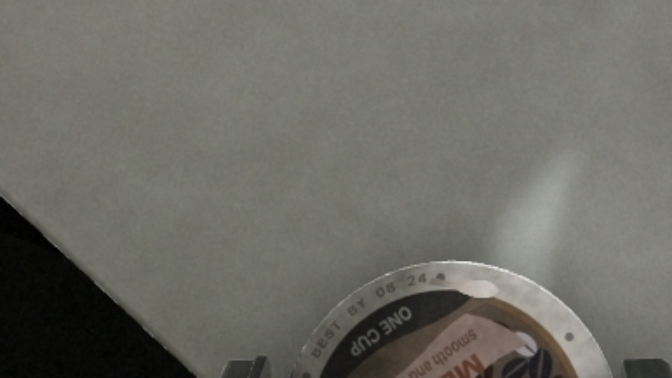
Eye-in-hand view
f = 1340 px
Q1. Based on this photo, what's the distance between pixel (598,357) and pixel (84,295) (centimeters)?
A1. 97.5 cm

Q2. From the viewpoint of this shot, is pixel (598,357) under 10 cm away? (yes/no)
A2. No

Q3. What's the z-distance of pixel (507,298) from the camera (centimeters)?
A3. 19.8 cm

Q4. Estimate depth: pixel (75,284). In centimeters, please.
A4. 113.8 cm

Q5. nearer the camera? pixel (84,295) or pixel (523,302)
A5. Pixel (523,302)

